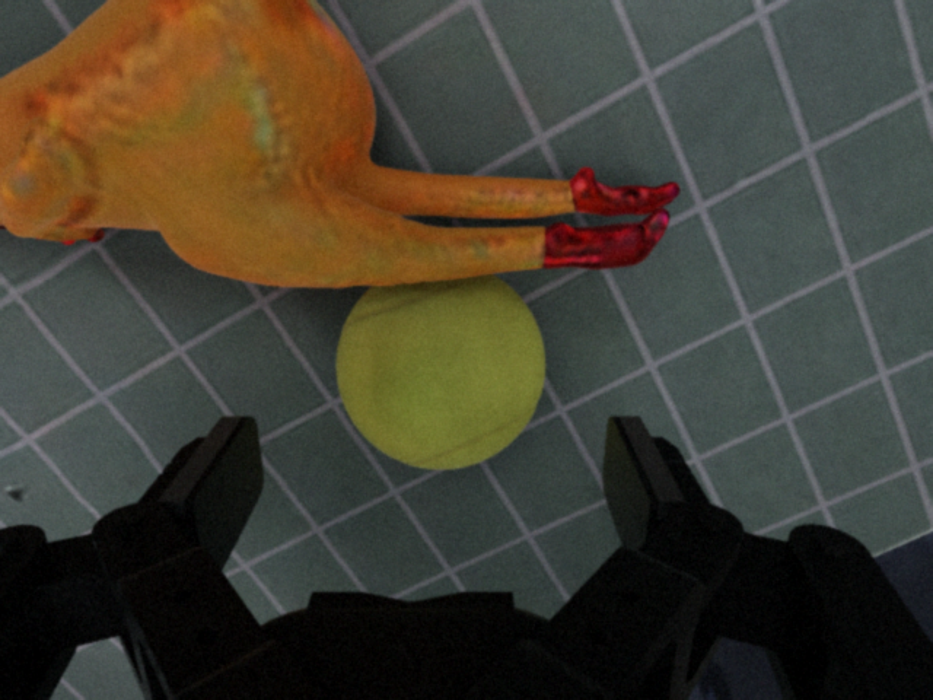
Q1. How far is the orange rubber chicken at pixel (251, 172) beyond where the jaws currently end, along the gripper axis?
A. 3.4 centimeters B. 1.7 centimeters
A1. B

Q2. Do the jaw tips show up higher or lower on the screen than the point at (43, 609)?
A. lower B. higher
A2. B

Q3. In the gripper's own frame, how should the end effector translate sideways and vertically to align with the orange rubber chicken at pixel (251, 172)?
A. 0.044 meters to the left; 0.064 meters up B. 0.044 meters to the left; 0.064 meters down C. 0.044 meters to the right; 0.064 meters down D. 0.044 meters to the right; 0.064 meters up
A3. A

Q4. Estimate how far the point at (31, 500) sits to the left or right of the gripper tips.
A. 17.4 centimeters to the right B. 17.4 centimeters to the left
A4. B

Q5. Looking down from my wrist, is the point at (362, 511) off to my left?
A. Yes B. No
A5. A

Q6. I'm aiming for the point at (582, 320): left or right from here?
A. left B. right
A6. B

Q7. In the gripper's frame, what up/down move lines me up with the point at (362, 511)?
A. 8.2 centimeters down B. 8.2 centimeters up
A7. A

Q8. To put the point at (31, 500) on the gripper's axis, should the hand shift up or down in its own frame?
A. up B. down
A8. B

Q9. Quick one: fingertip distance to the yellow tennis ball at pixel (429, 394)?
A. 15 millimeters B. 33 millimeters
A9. A

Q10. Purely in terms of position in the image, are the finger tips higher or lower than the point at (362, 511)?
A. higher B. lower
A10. A

